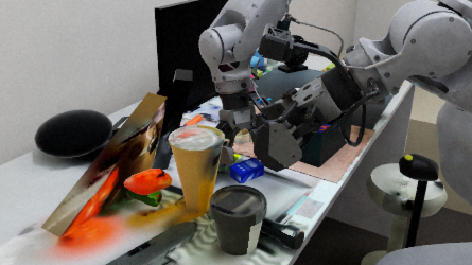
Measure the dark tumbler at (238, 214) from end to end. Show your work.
True size ≈ 11.3 cm
Opposite edges: (238, 185), (238, 255)
Size in the image = 255 - 185 = 70 px
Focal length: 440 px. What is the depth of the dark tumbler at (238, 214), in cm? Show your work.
Distance from the camera = focal length × true size / size in the image = 440 × 11.3 / 70 = 71.0 cm
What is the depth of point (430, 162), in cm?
129.2
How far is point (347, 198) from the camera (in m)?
1.939
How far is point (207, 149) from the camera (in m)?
0.753
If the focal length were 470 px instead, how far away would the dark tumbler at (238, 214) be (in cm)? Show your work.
Distance from the camera = focal length × true size / size in the image = 470 × 11.3 / 70 = 75.9 cm
